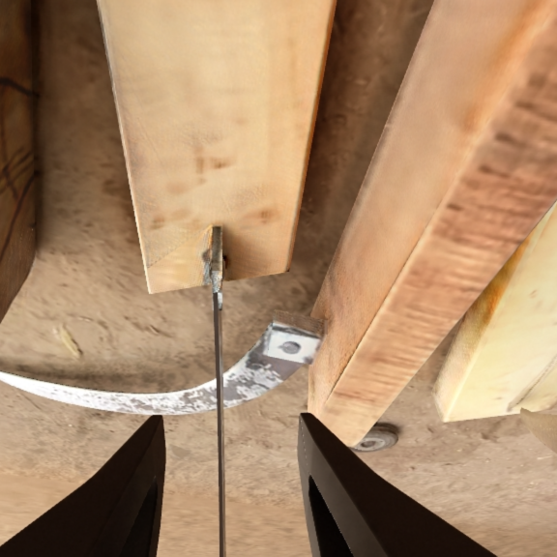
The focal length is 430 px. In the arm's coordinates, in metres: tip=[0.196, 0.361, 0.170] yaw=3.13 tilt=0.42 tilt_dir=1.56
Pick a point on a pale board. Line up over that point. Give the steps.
Pale board: pixel (242, 118)
Where the gripper would land: (224, 176)
Error right in the image ≈ 0.008 m
Error up in the image ≈ 0.027 m
Image right, in the arm's axes = (cos(yaw), sin(yaw)) = (cos(3.13), sin(3.13)) = (-1.000, 0.012)
Image up, in the arm's axes = (-sin(yaw), cos(yaw)) = (-0.012, -1.000)
Move = error right × image right + error up × image up = 0.008 × (-1.000, 0.012) + 0.027 × (-0.012, -1.000) = (-0.008, -0.027) m
New position = tip + move = (0.196, 0.361) + (-0.008, -0.027) = (0.188, 0.334) m
Length of the move = √((-0.008)² + (-0.027)²) = 0.028 m
Lined up before moving (within 0.02 m)? 0.028 ≥ 0.02, so no
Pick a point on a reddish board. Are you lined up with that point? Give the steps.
Reddish board: pixel (465, 153)
Where the gripper would land: (224, 176)
Error right in the image ≈ 0.063 m
Error up in the image ≈ 0.047 m
Image right, in the arm's axes = (cos(yaw), sin(yaw)) = (cos(3.13), sin(3.13)) = (-1.000, 0.012)
Image up, in the arm's axes = (-sin(yaw), cos(yaw)) = (-0.012, -1.000)
Move = error right × image right + error up × image up = 0.063 × (-1.000, 0.012) + 0.047 × (-0.012, -1.000) = (-0.064, -0.046) m
New position = tip + move = (0.196, 0.361) + (-0.064, -0.046) = (0.132, 0.315) m
Length of the move = √((-0.064)² + (-0.046)²) = 0.079 m
Lined up (within 0.02 m)? 0.079 ≥ 0.02, so no
